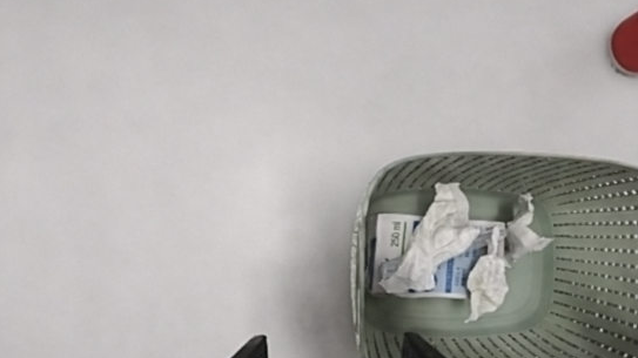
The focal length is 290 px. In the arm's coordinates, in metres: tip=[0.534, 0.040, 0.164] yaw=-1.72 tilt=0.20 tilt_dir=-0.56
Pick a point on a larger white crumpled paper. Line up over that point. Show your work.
Larger white crumpled paper: pixel (447, 232)
Where the gripper would land: (319, 282)
Gap right in the picture: about 0.088 m
Gap up in the picture: about 0.046 m
Picture right, in the arm's axes = (cos(yaw), sin(yaw)) = (cos(-1.72), sin(-1.72)) = (-0.149, -0.989)
Picture up, in the arm's axes = (-sin(yaw), cos(yaw)) = (0.989, -0.149)
Move = gap right * picture right + gap up * picture up = 0.088 * (-0.149, -0.989) + 0.046 * (0.989, -0.149) = (0.032, -0.094) m
New position = tip + move = (0.534, 0.040) + (0.032, -0.094) = (0.566, -0.054) m
Distance to move = sqrt(0.032^2 + (-0.094)^2) = 0.099 m
Already lined up (within 0.02 m)? 0.099 >= 0.02, so no
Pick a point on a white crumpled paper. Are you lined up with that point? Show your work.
White crumpled paper: pixel (517, 235)
Where the gripper would land: (319, 282)
Gap right in the picture: about 0.147 m
Gap up in the picture: about 0.043 m
Picture right, in the arm's axes = (cos(yaw), sin(yaw)) = (cos(-1.72), sin(-1.72)) = (-0.149, -0.989)
Picture up, in the arm's axes = (-sin(yaw), cos(yaw)) = (0.989, -0.149)
Move = gap right * picture right + gap up * picture up = 0.147 * (-0.149, -0.989) + 0.043 * (0.989, -0.149) = (0.021, -0.152) m
New position = tip + move = (0.534, 0.040) + (0.021, -0.152) = (0.555, -0.112) m
Distance to move = sqrt(0.021^2 + (-0.152)^2) = 0.153 m
Lined up (within 0.02 m)? 0.153 >= 0.02, so no
